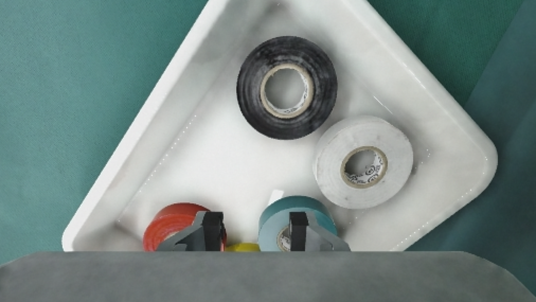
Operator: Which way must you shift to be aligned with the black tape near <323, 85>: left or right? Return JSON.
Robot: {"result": "right"}
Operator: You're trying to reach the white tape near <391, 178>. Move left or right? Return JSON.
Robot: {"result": "right"}
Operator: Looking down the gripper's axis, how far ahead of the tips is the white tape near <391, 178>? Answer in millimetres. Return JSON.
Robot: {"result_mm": 57}
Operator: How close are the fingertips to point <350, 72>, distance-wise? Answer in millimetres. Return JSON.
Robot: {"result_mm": 130}
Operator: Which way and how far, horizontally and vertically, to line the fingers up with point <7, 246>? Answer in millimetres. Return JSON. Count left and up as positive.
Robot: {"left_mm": 264, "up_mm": -90}
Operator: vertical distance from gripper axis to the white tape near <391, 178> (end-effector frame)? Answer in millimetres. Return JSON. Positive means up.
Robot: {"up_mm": 2}
